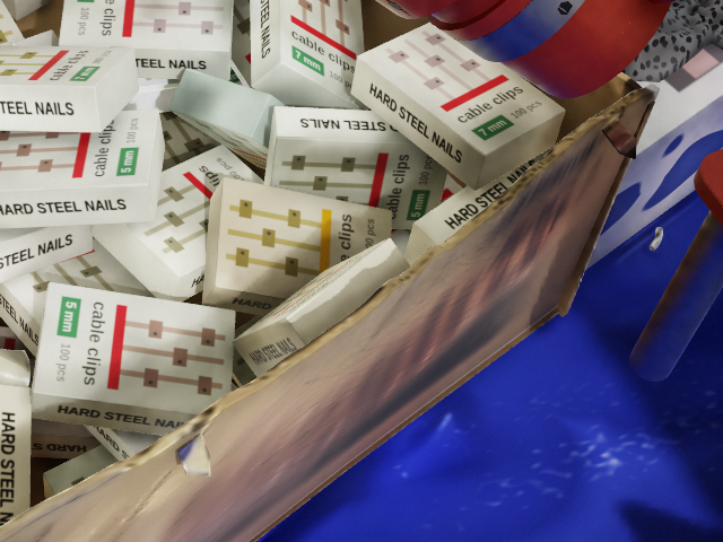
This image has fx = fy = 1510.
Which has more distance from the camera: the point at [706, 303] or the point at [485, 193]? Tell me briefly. The point at [485, 193] is more distant.
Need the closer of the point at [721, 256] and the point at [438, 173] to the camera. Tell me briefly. The point at [721, 256] is the nearer one.
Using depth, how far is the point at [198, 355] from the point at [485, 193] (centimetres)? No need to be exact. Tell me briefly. They're about 17 centimetres apart.
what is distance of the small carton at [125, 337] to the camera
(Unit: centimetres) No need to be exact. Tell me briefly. Somewhere near 72 centimetres.
